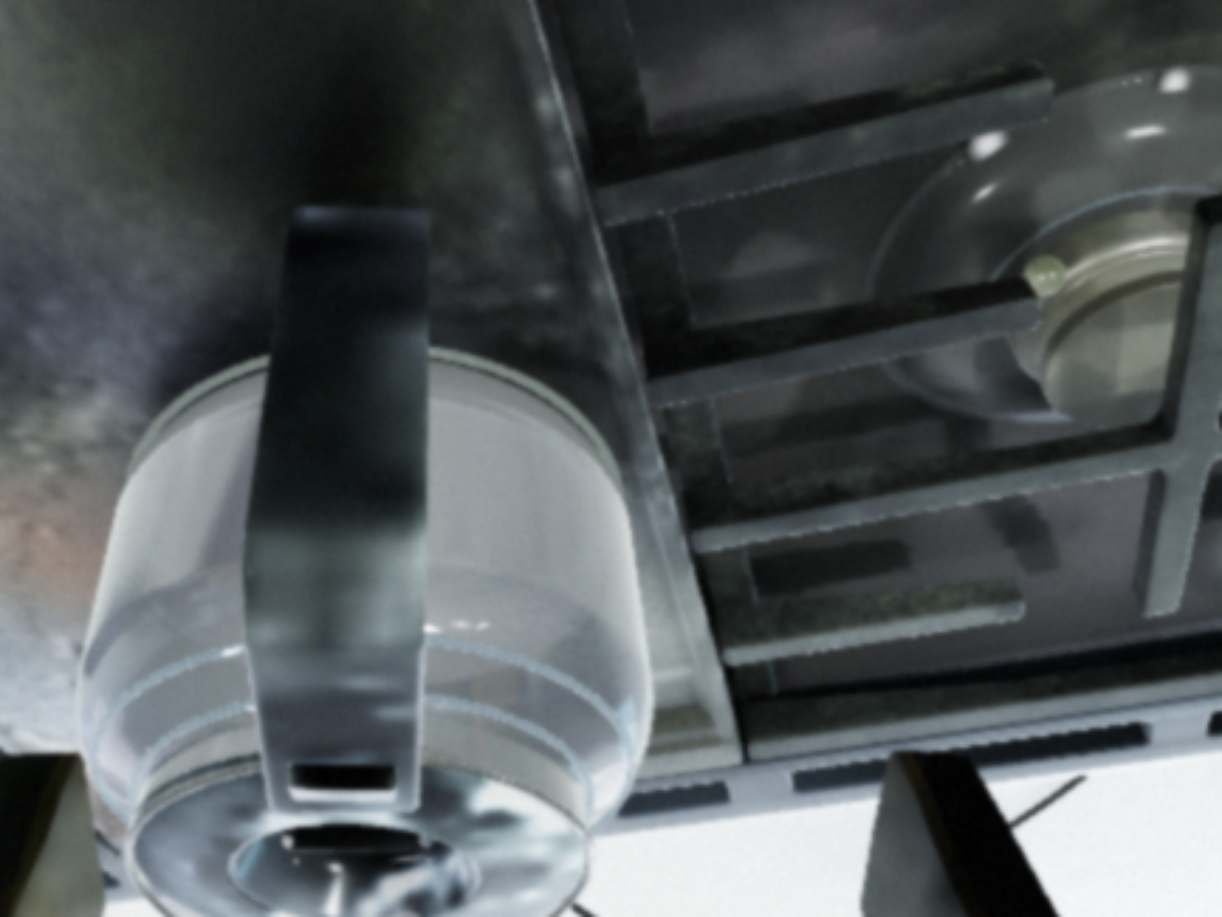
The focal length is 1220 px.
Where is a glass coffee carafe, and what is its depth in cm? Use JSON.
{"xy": [452, 706], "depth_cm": 22.4}
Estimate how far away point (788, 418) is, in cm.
38.9
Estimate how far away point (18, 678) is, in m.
0.37
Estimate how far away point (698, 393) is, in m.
0.28
